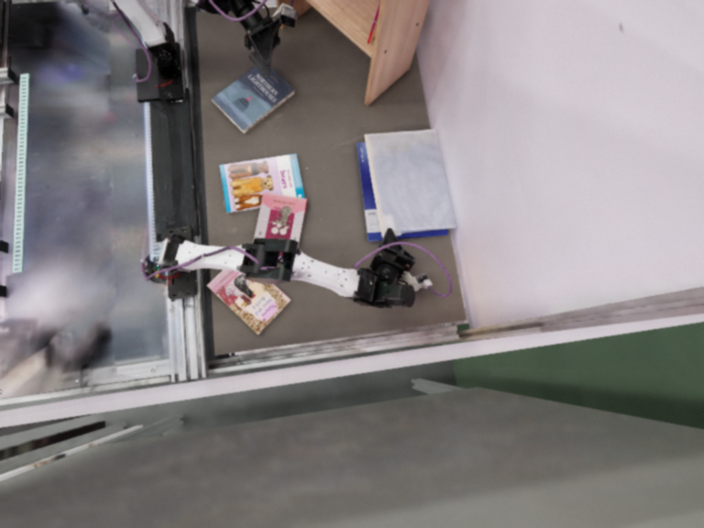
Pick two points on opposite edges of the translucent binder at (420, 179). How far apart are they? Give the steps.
Actual span ≈ 23.4 cm
Opposite edges: (373, 187), (446, 175)
Apparent span = √((446 - 373)² + (187 - 175)²) = 74 px
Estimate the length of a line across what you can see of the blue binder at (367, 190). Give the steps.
Actual span ≈ 31.5 cm
Opposite edges: (361, 142), (375, 241)
Apparent span = √((375 - 361)² + (241 - 142)²) = 100 px
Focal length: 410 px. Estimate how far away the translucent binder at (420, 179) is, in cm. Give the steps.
Distance = focal length · actual span / apparent span = 410 · 23.4 / 74 = 129.6 cm
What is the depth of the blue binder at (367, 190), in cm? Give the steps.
Distance = focal length · actual span / apparent span = 410 · 31.5 / 100 = 129.2 cm
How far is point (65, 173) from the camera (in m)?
1.172
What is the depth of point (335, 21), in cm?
109.9
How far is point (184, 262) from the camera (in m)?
0.967
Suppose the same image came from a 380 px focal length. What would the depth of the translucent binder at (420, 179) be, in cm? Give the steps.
Distance = focal length · actual span / apparent span = 380 · 23.4 / 74 = 120.2 cm
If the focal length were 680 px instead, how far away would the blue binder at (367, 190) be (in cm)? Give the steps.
Distance = focal length · actual span / apparent span = 680 · 31.5 / 100 = 214.2 cm
